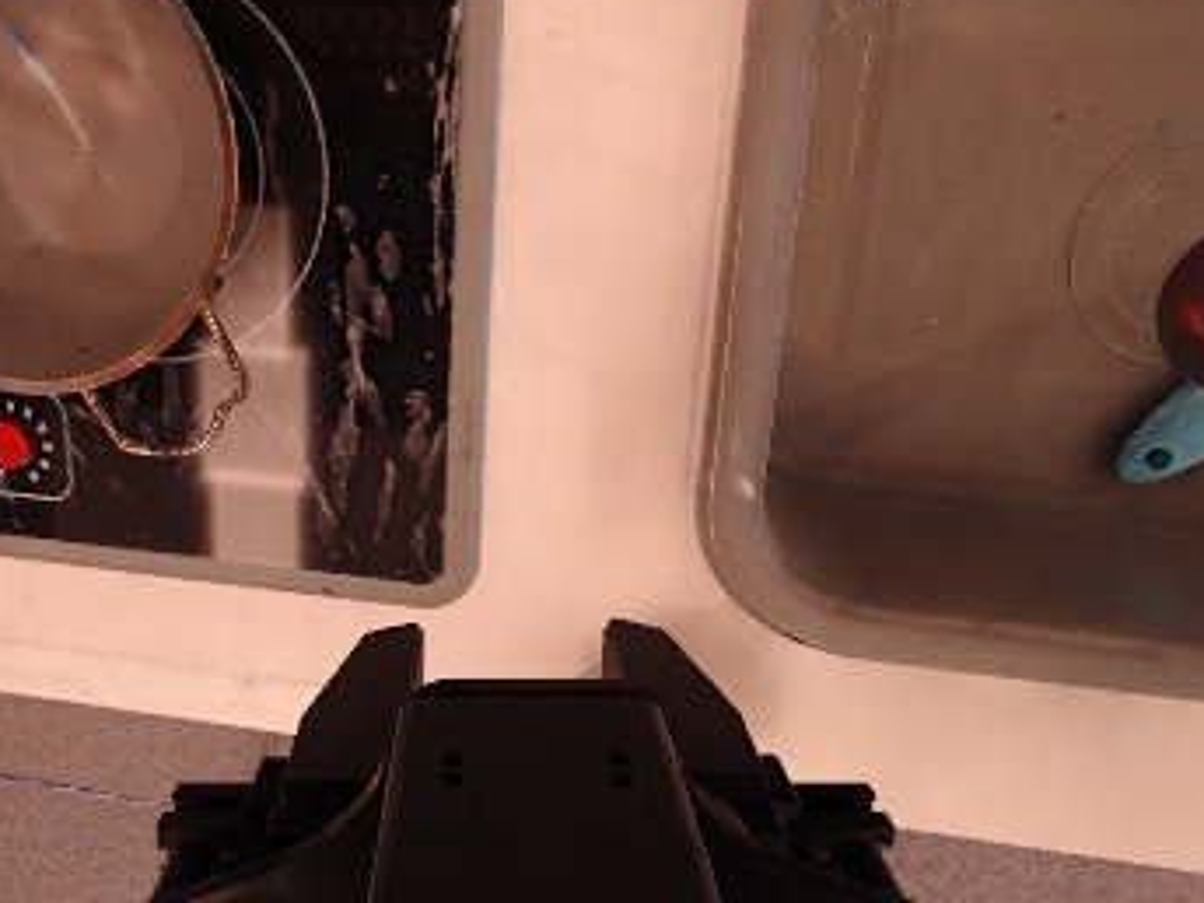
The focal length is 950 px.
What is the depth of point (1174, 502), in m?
0.262
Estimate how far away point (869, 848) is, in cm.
12.6
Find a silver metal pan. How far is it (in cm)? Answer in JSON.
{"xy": [50, 96], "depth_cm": 21.7}
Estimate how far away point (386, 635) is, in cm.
16.6
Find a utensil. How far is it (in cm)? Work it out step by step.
Position in the image: (1195, 418)
Opposite edges: (1162, 402), (1201, 461)
Apparent size = sqrt((1201 - 1162)**2 + (461 - 402)**2) = 71 px
Physical size ~ 1.8 cm
Distance from the camera = focal length * physical size / apparent size = 950 * 1.8 / 71 = 24.1 cm
